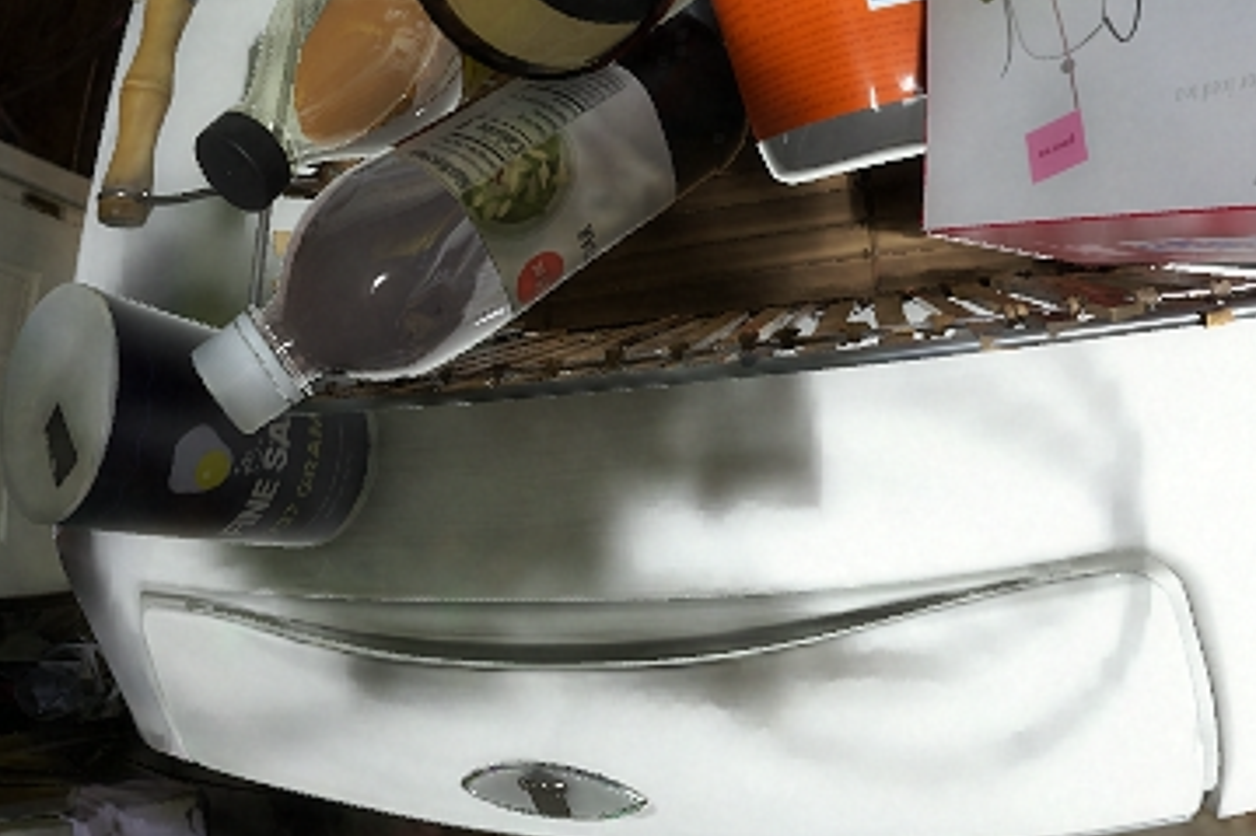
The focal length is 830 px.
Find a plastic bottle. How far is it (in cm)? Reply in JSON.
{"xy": [460, 274], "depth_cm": 22.4}
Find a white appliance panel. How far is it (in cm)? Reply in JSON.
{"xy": [1093, 687], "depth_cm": 23.5}
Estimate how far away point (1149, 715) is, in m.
0.229
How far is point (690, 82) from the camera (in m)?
0.249
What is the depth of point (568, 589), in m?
0.297
